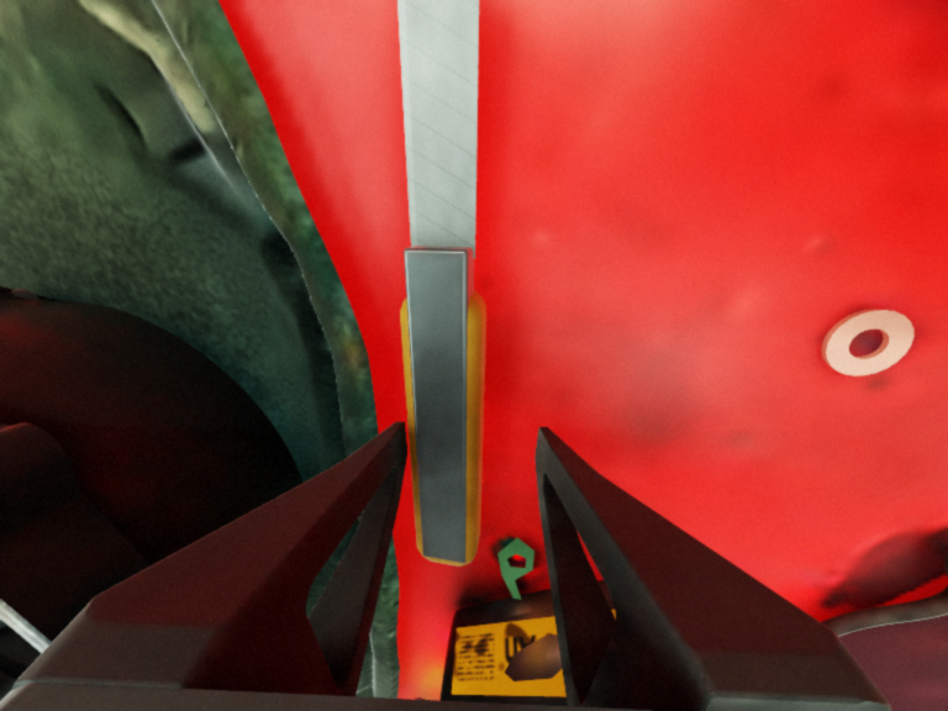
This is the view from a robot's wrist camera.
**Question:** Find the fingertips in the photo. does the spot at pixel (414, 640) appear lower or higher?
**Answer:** lower

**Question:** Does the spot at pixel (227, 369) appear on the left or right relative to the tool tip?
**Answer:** left

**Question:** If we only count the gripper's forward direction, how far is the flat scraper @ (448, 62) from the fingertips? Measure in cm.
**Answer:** 1.0 centimeters

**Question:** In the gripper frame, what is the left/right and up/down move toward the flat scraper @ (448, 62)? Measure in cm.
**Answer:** 0.5 centimeters left, 10.1 centimeters up

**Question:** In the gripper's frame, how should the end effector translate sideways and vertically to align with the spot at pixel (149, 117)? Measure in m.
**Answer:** 0.092 meters left, 0.093 meters up

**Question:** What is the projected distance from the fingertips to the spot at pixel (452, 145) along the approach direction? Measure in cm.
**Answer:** 0.8 centimeters

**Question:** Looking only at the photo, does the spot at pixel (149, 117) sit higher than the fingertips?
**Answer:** yes

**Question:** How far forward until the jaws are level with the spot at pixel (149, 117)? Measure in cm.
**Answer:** 2.5 centimeters

